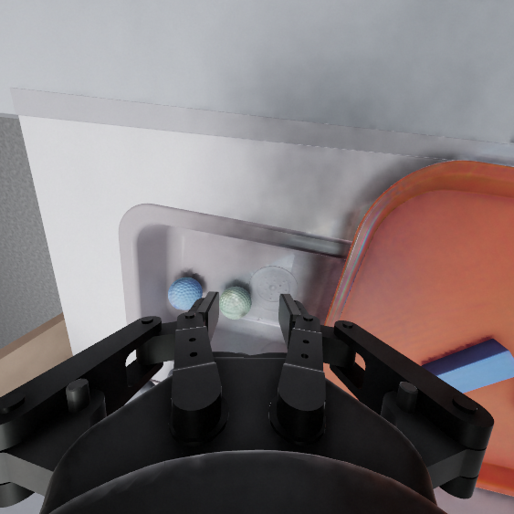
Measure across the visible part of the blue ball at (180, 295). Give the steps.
Real span ≈ 3.8 cm
Edges: (172, 304), (196, 281)
Span in pixels = √((196 - 172)² + (304 - 281)²) = 33 px
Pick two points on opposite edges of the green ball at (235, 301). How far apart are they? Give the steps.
Real span ≈ 3.8 cm
Edges: (235, 286), (235, 319)
Span in pixels = 319 - 286 = 33 px
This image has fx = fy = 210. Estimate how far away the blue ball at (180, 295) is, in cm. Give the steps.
Distance = focal length · real span / span in pixels = 210 · 3.8 / 33 = 24.2 cm
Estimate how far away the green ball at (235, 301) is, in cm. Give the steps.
Distance = focal length · real span / span in pixels = 210 · 3.8 / 33 = 24.2 cm
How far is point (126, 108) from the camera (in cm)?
16.0
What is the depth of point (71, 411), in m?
0.061
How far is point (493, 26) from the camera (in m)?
0.124
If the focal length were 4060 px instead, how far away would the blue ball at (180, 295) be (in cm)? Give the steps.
Distance = focal length · real span / span in pixels = 4060 · 3.8 / 33 = 467.5 cm
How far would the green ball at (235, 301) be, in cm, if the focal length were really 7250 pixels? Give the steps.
Distance = focal length · real span / span in pixels = 7250 · 3.8 / 33 = 834.8 cm
